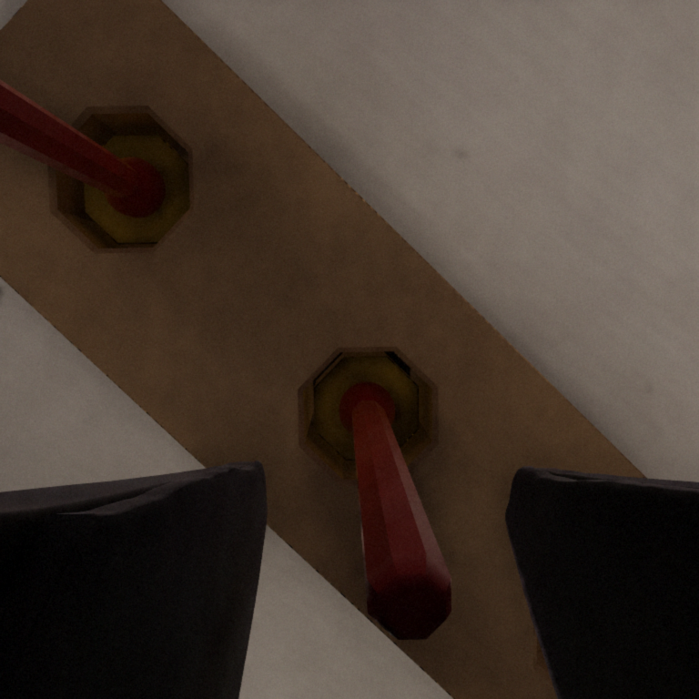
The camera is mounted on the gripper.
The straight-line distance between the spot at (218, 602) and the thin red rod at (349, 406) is six centimetres.
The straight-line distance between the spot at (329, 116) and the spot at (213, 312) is seven centimetres.
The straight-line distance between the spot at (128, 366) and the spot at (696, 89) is fifteen centimetres.
